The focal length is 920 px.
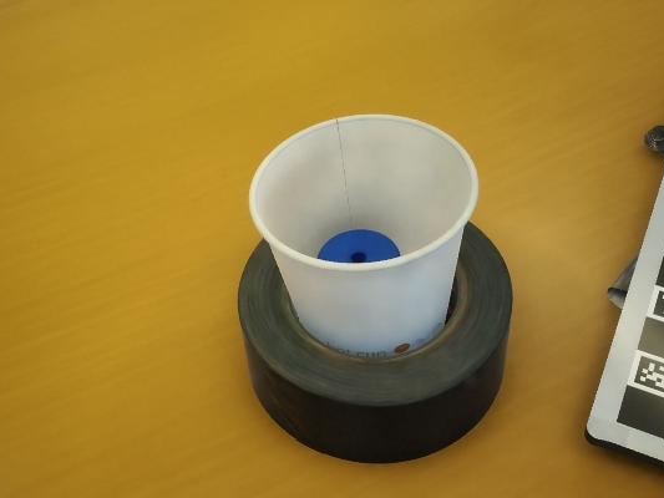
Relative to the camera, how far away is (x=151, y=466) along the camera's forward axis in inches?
15.99

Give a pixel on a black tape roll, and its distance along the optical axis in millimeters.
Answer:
(324, 416), 378 millimeters

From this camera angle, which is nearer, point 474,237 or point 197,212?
point 474,237

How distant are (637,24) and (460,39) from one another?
0.386 feet

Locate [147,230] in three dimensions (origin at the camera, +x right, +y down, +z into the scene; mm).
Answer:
(-102, -10, 509)

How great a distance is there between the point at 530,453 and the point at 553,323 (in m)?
0.074

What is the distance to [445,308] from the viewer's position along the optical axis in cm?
39.0

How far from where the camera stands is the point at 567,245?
47.5 cm

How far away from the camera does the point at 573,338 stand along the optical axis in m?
0.434

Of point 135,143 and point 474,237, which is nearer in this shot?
point 474,237

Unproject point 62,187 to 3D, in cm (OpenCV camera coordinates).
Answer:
(-15.8, -3.6, 53.9)

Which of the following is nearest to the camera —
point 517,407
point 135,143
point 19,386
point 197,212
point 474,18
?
point 517,407

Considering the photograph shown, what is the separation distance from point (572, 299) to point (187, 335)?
19.1 centimetres

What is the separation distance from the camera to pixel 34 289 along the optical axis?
485mm

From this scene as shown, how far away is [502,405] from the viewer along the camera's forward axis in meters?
0.412

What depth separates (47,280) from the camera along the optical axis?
489 mm

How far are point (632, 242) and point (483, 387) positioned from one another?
139 mm

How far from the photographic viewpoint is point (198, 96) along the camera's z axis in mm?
589
